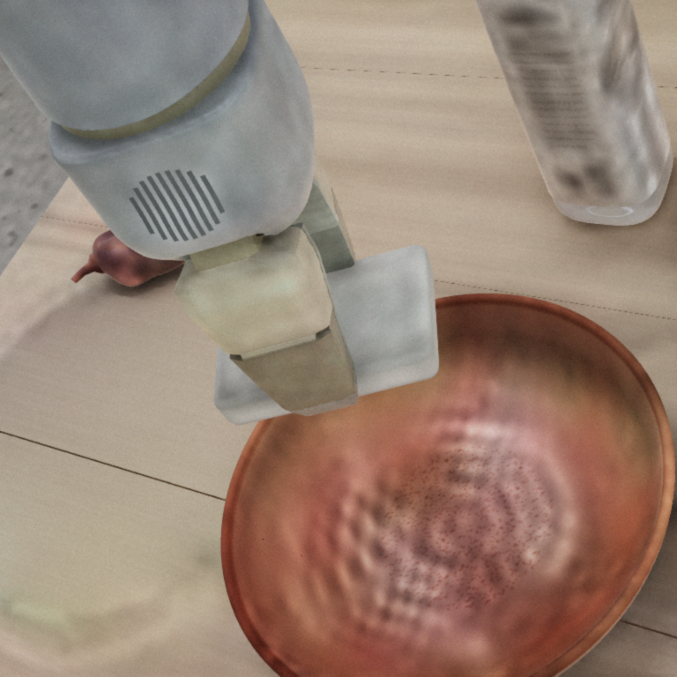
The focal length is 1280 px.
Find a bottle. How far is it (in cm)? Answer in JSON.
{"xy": [555, 56], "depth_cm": 58.9}
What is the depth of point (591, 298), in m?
0.660
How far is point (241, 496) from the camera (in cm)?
61.2
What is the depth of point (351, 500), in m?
0.630
